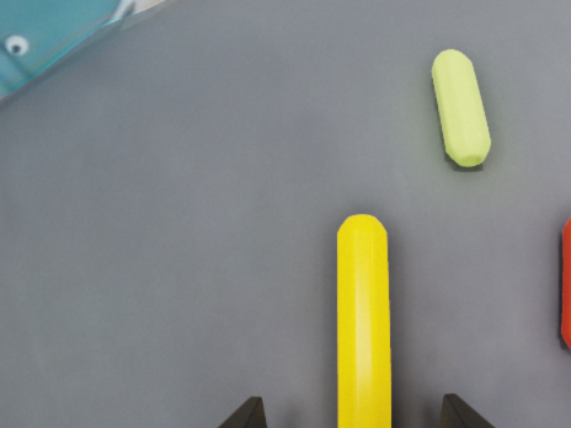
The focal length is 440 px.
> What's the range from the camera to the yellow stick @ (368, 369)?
Around 13.2 centimetres
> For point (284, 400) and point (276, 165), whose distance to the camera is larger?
Point (276, 165)
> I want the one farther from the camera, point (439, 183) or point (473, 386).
Point (439, 183)
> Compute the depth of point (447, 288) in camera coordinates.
Around 15.4 centimetres
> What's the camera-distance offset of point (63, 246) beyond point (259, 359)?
Around 2.9 centimetres
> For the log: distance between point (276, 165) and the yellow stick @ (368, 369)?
Around 9.1 centimetres
